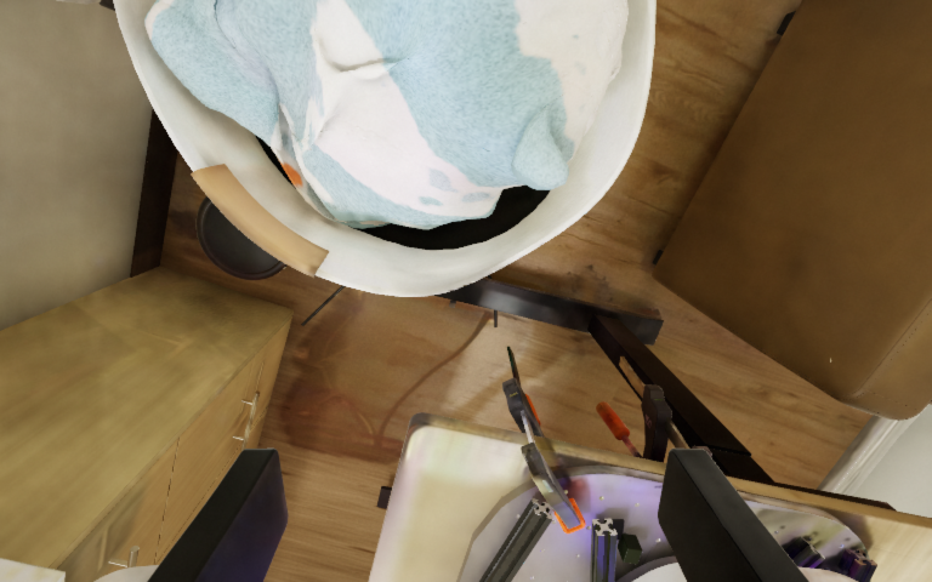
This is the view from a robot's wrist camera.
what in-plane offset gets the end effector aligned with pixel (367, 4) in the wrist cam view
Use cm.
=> left by 6.8 cm, up by 16.7 cm
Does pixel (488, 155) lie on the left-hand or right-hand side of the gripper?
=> right
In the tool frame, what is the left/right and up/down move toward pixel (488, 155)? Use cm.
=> right by 1.3 cm, up by 7.0 cm
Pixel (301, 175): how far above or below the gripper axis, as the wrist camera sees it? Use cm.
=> up by 5.1 cm
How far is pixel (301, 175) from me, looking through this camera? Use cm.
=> 41.9 cm
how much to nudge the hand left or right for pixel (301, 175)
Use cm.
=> left by 16.5 cm
